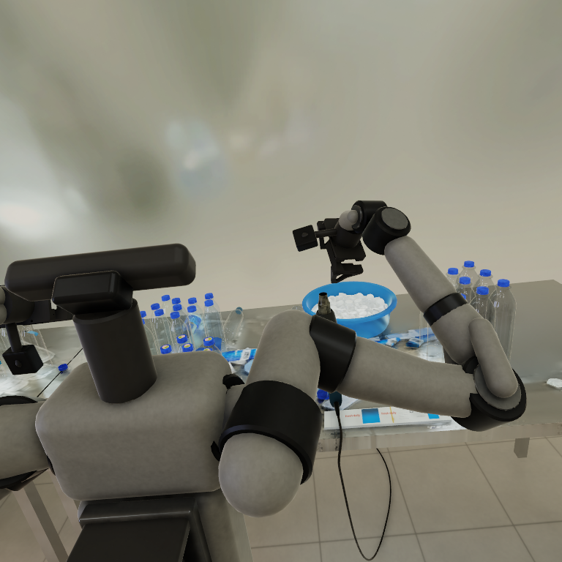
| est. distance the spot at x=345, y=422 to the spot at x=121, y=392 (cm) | 70.3 |
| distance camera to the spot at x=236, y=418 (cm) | 37.6 |
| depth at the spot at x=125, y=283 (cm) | 36.7 |
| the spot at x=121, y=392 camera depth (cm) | 38.6 |
